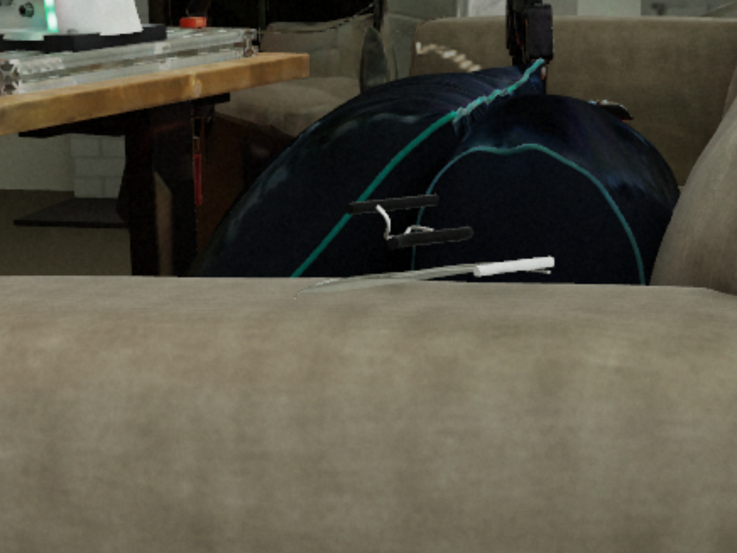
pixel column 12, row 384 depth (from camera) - 78.9 cm
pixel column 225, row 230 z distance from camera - 117.3 cm
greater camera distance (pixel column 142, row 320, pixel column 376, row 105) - pixel column 376, row 105
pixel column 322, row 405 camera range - 74.1 cm
